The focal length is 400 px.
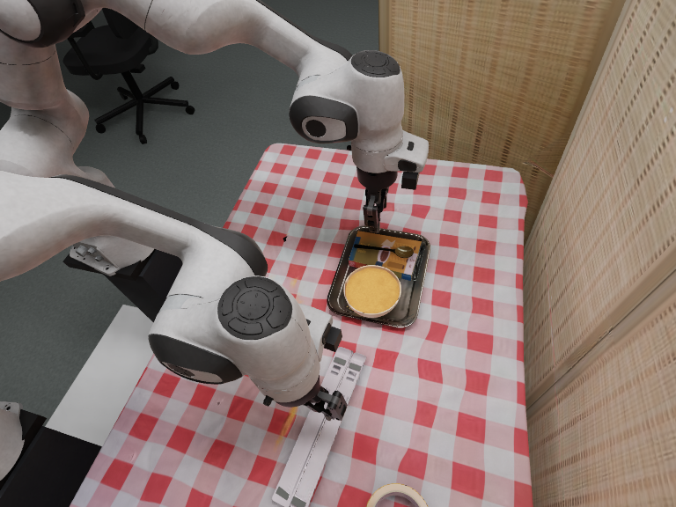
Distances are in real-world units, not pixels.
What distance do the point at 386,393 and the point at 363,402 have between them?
49 mm

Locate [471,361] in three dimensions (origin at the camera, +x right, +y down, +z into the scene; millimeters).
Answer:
(262, 212, 793)

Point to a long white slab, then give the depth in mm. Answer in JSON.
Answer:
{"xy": [307, 456], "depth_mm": 709}

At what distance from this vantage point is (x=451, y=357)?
2.628 feet

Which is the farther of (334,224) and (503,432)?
(334,224)

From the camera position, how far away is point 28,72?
612 millimetres

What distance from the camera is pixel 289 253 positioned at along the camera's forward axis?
991 millimetres

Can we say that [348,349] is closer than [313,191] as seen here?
Yes

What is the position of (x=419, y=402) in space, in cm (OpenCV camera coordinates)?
(15.3, 28.0, 75.7)

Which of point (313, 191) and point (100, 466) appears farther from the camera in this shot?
point (313, 191)

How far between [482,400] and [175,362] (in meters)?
0.571

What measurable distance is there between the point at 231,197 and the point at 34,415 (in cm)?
152.4

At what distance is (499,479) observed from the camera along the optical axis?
673mm

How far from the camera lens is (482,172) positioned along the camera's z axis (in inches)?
42.94

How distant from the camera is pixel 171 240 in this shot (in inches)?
18.55

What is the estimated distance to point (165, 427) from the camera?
0.775 m

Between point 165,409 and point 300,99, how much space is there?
639mm

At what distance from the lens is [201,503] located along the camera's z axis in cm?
69.4
